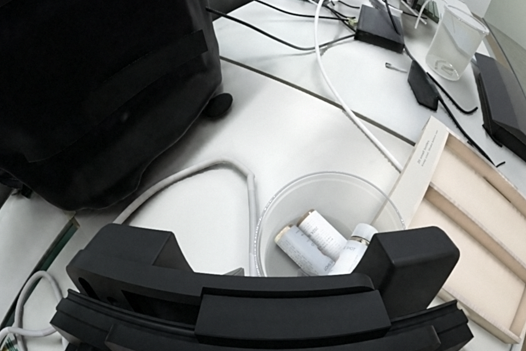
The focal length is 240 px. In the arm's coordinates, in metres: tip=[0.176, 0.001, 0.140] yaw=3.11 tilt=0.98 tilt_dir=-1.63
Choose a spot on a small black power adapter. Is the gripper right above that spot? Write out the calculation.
Small black power adapter: pixel (420, 81)
Going straight down, the gripper lands at: (268, 280)
Offset right in the picture ≈ 0.279 m
Offset up in the picture ≈ 0.305 m
Picture right, in the arm's axes = (cos(yaw), sin(yaw)) = (cos(3.11), sin(3.11)) = (-1.000, 0.032)
Picture up, in the arm's axes = (-sin(yaw), cos(yaw)) = (-0.032, -1.000)
Move = offset right * picture right + offset up * picture up = 0.279 * (-1.000, 0.032) + 0.305 * (-0.032, -1.000) = (-0.289, -0.296) m
Goal = tip + move = (0.176, 0.001) + (-0.289, -0.296) = (-0.113, -0.295) m
Length of the move = sqrt((-0.289)^2 + (-0.296)^2) = 0.414 m
Lined up (within 0.02 m)? 0.414 >= 0.02, so no
